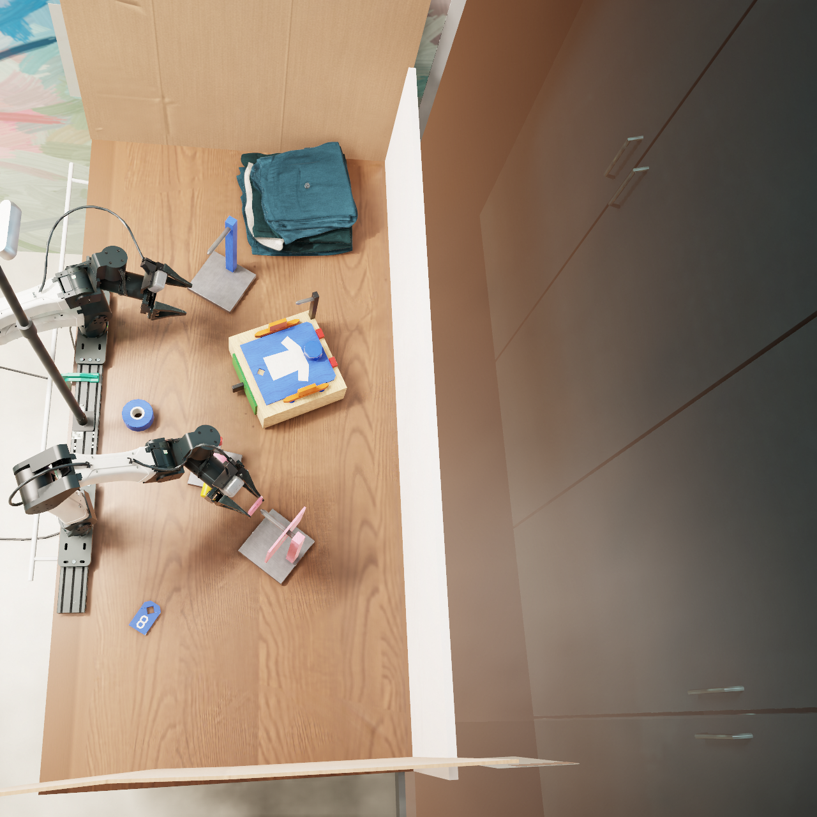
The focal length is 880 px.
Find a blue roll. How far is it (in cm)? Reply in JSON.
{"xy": [130, 407], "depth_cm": 214.5}
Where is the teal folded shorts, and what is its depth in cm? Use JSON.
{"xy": [316, 189], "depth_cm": 236.0}
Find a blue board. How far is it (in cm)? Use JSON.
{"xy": [277, 346], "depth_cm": 221.3}
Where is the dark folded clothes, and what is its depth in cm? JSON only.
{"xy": [342, 241], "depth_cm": 238.4}
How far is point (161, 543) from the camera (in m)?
2.085
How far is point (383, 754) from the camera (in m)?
2.020
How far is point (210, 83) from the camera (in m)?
2.235
